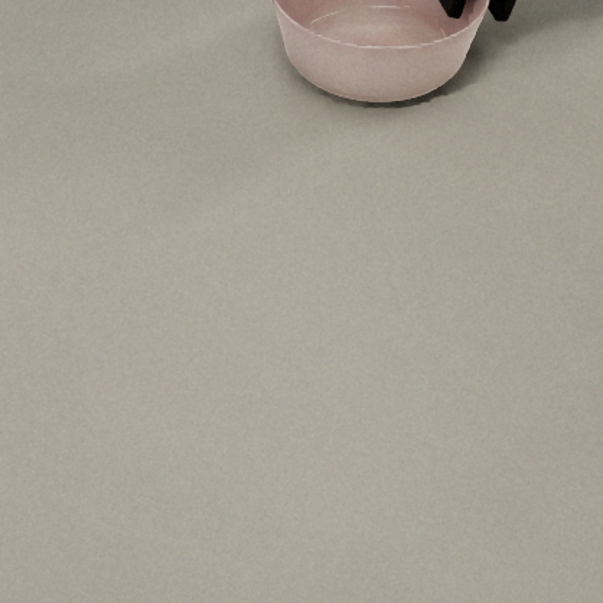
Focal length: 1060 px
Relative to the camera, the surface at (202, 13) sits at a depth of 63.1 centimeters.
The depth at the pink bowl near (390, 23) is 62.1 centimeters.
The distance from the surface at (547, 571) to the pink bowl near (390, 23) is 35.3 centimeters.
